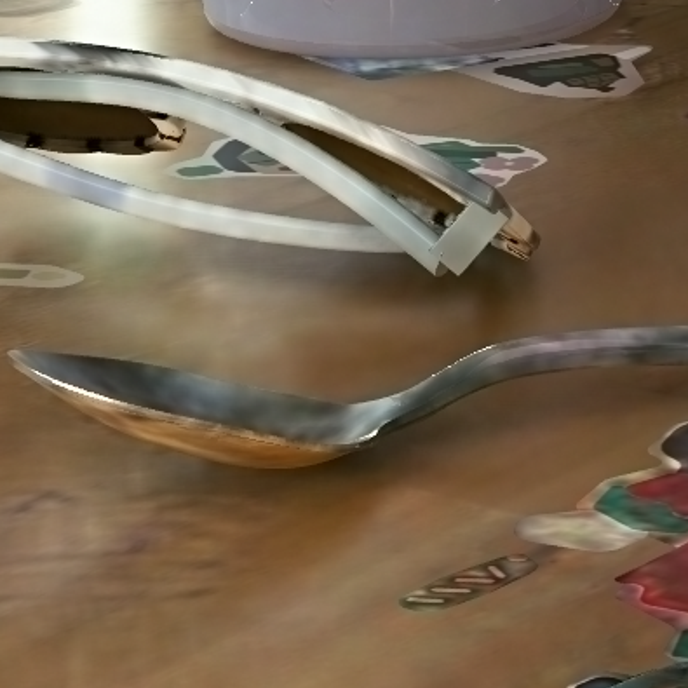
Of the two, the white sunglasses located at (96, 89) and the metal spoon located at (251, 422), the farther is the white sunglasses.
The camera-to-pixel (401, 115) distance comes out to 63.2 centimetres.
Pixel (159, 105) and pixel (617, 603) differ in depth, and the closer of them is pixel (617, 603).
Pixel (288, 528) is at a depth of 43.6 centimetres.
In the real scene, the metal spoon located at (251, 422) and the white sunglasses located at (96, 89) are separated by 9.6 centimetres, point to point.
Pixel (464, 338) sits 50.7 centimetres from the camera.
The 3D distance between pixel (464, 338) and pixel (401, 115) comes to 13.2 centimetres.
